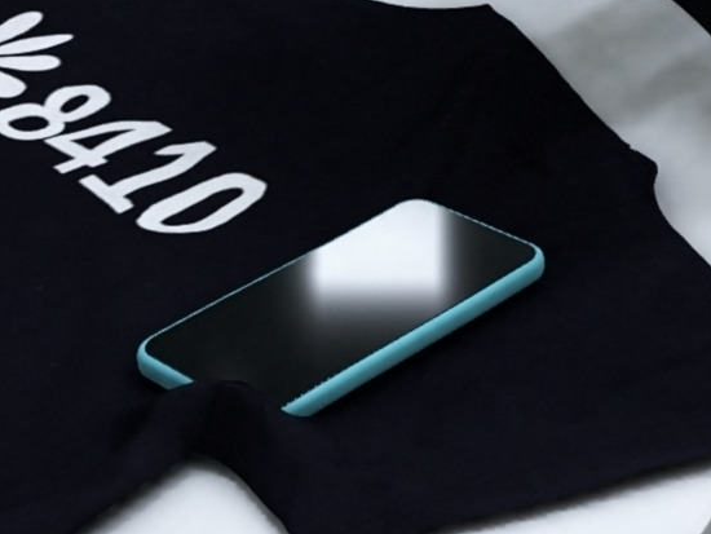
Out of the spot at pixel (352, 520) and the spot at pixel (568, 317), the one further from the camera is the spot at pixel (568, 317).
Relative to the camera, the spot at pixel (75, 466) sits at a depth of 65.7 centimetres.
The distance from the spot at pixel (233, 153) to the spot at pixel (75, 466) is 21.5 centimetres.
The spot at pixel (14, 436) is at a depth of 67.8 centimetres.
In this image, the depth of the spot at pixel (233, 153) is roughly 83.6 centimetres.
